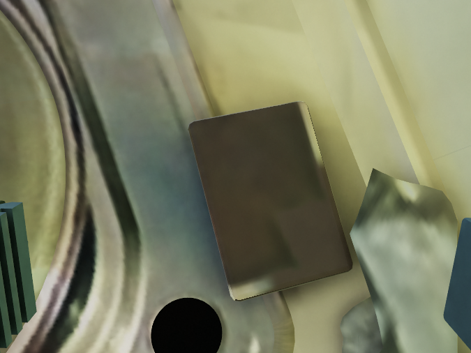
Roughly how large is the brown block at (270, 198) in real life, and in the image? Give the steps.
Physical span ≈ 9.6 cm
Edges: (248, 110), (293, 287)
Span in the image = √((293 − 248)² + (287 − 110)²) = 183 px
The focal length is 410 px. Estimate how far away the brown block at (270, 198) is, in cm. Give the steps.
Depth = focal length × physical span ÷ span in the image = 410 × 9.6 ÷ 183 = 21.5 cm
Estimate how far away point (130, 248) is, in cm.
22.8
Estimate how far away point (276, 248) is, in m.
0.213
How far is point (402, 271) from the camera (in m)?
0.199
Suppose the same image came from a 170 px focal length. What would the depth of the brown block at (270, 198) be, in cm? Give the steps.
Depth = focal length × physical span ÷ span in the image = 170 × 9.6 ÷ 183 = 8.9 cm
